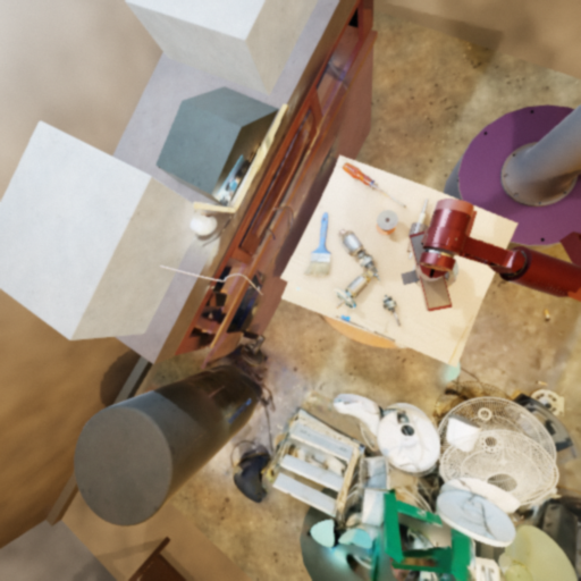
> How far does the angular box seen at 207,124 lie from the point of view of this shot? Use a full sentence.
The angular box seen at 207,124 lies at roughly 697 millimetres from the camera.
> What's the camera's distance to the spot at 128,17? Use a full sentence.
The spot at 128,17 sits 837 millimetres from the camera.
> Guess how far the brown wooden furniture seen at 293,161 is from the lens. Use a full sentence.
The brown wooden furniture seen at 293,161 is at a depth of 987 millimetres.
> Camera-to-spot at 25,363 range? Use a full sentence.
Measured from the camera, the spot at 25,363 is 1153 millimetres away.
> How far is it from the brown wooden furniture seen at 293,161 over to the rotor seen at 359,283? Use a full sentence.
A straight line from the brown wooden furniture seen at 293,161 to the rotor seen at 359,283 would be 452 millimetres long.
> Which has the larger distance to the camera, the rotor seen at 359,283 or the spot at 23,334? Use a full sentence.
Checking the rotor seen at 359,283 against the spot at 23,334, the farther from the camera turns out to be the spot at 23,334.
